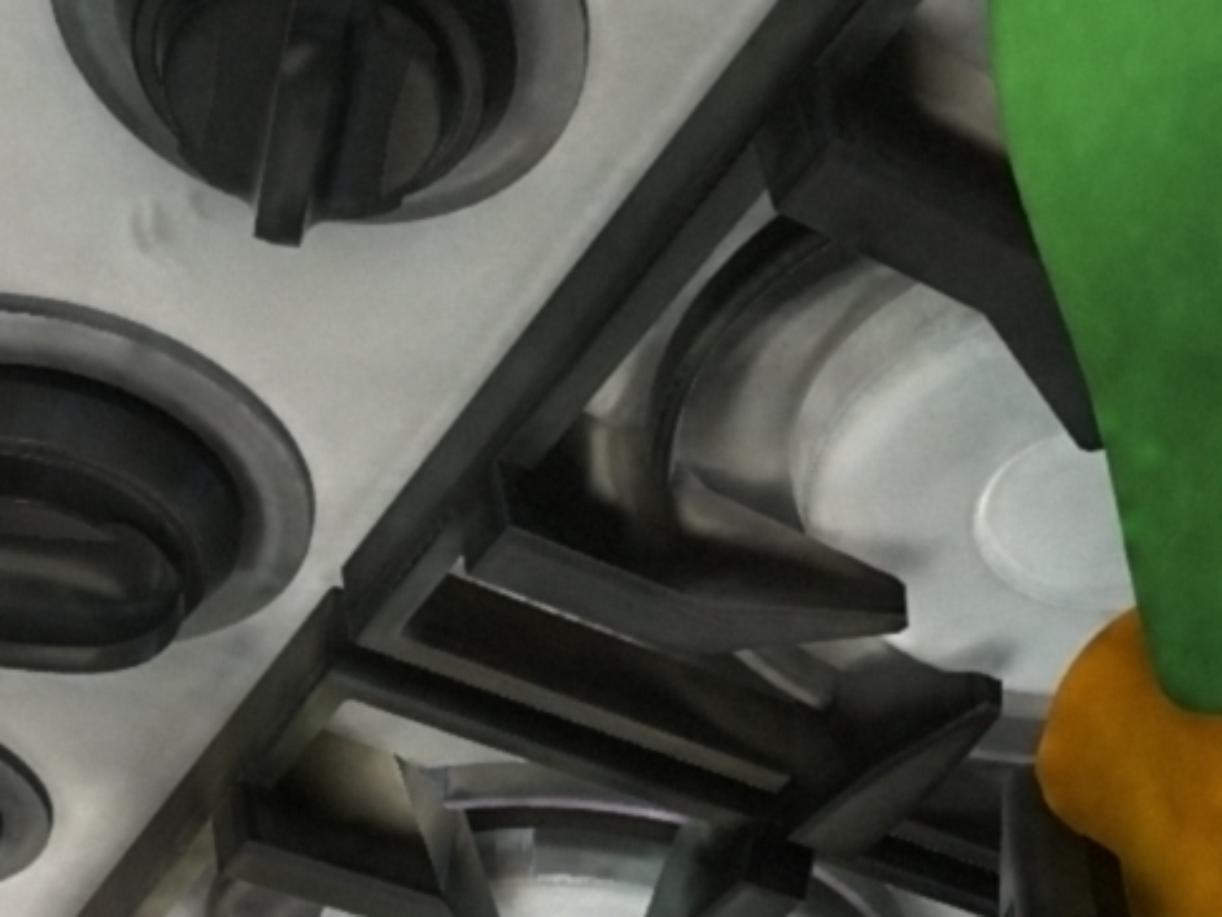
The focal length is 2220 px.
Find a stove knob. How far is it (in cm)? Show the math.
Location: (36, 466)
Edges: (29, 671), (54, 368)
Size in the image = sqrt((54 - 29)^2 + (671 - 368)^2) = 304 px
Physical size ≈ 3.4 cm
Distance from the camera = focal length * physical size / size in the image = 2220 * 3.4 / 304 = 24.8 cm
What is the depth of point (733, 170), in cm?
21.3
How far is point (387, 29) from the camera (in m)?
0.196
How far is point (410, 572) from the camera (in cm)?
26.1
